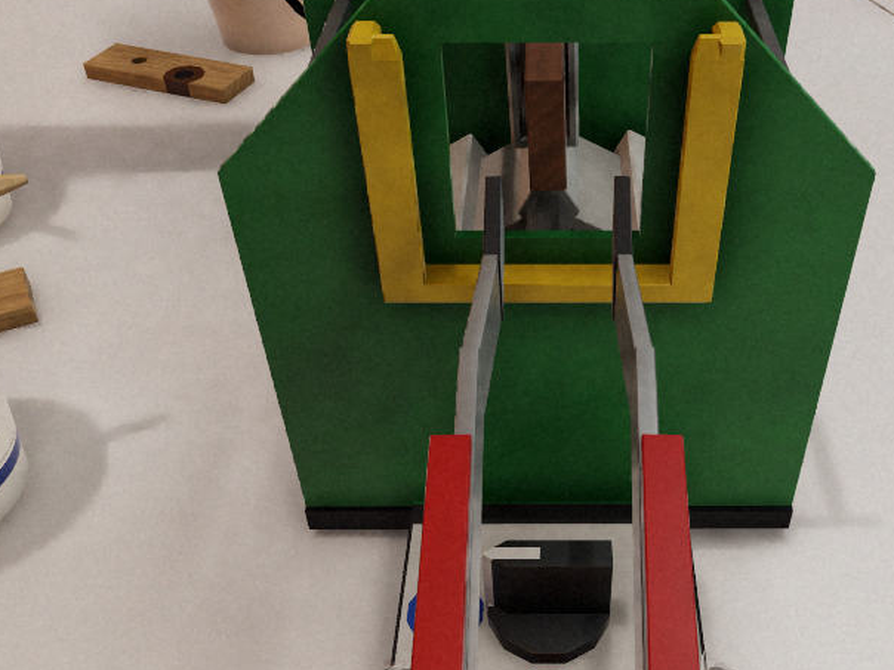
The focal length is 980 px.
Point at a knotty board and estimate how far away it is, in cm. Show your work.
Pixel: (185, 71)
Edge pixels: (89, 59), (248, 87)
Apparent size = √((248 - 89)² + (87 - 59)²) = 161 px
Physical size ≈ 8.3 cm
Distance from the camera = focal length · physical size / apparent size = 980 · 8.3 / 161 = 50.5 cm
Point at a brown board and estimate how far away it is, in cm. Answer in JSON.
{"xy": [549, 157], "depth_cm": 20.7}
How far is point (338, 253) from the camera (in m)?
0.216
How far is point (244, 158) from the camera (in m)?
0.200
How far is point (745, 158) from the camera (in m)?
0.201
